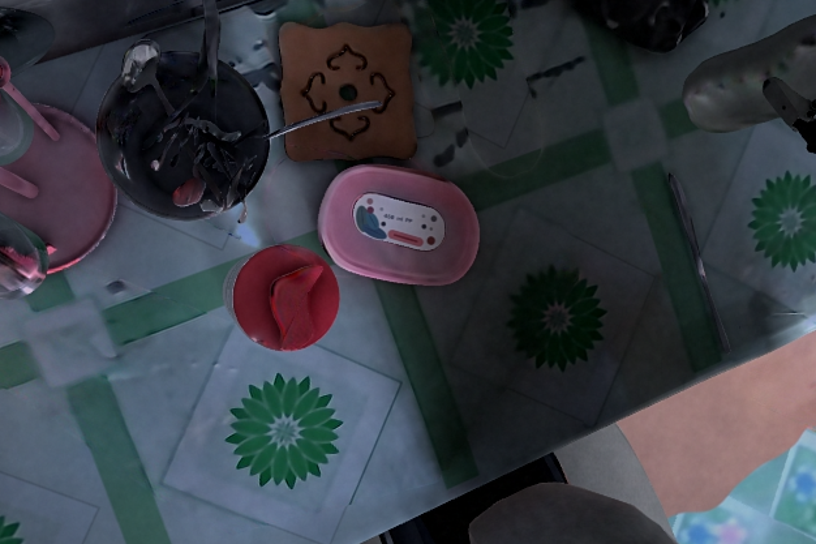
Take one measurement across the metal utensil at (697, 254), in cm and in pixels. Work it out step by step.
Physical span ≈ 22.6 cm
Edge pixels: (672, 173), (729, 353)
Apparent span = sqrt((729 - 672)^2 + (353 - 173)^2) = 189 px
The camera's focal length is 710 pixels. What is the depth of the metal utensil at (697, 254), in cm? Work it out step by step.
Distance = focal length * physical span / apparent span = 710 * 22.6 / 189 = 84.9 cm
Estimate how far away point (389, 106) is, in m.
0.76
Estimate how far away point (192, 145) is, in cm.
72.2
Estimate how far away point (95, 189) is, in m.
0.70
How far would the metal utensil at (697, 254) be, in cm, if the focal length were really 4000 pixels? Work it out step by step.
Distance = focal length * physical span / apparent span = 4000 * 22.6 / 189 = 478.3 cm
